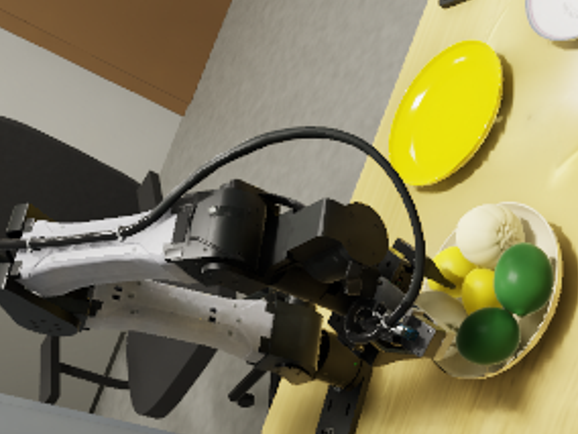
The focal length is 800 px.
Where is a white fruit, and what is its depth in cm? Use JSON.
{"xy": [477, 231], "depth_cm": 81.3}
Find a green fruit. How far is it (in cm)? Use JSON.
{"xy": [497, 335], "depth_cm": 77.2}
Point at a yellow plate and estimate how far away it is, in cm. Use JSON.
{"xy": [444, 123], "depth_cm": 104.1}
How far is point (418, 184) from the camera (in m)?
1.00
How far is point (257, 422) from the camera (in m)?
2.59
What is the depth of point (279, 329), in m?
0.90
